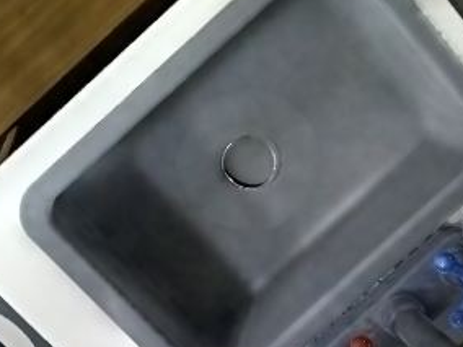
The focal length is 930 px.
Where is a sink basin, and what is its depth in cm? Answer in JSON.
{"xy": [201, 263], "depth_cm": 62.8}
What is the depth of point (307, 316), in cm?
57.1
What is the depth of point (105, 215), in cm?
61.3
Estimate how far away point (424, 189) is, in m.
0.582
